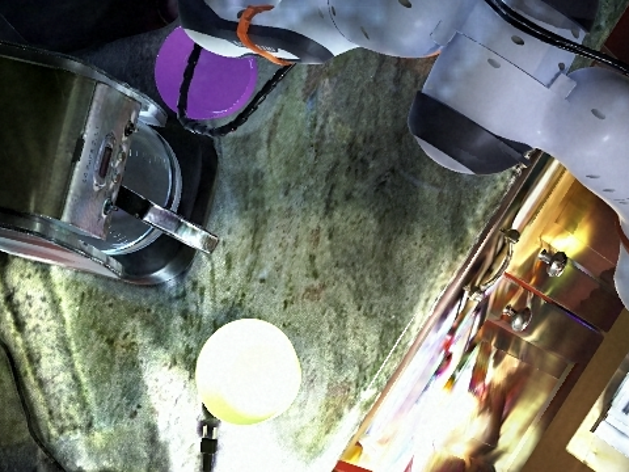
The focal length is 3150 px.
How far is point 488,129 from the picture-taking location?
2.87m

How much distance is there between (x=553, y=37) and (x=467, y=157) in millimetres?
140

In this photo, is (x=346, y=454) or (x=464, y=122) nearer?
(x=464, y=122)

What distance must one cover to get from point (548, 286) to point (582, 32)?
99.4 centimetres

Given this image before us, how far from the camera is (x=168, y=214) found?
3.40 meters

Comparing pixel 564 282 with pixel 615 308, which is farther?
pixel 615 308

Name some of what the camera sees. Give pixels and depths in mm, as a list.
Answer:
- pale yellow bowl [264, 373]: 3511 mm

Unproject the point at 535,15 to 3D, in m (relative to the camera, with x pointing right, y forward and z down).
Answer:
(0.201, 2.863, -0.201)

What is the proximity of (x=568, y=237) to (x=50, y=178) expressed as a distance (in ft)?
2.68

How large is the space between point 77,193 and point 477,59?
585 millimetres

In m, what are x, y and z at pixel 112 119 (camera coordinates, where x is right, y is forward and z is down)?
(-0.214, 3.318, -0.122)

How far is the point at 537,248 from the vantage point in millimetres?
3738

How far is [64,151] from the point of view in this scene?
10.713ft

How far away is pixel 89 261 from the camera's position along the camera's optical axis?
343.2cm

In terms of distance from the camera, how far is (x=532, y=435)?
13.629 feet

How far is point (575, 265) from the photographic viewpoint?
3920 millimetres

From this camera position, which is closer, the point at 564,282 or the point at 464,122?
the point at 464,122

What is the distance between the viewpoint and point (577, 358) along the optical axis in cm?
413.3
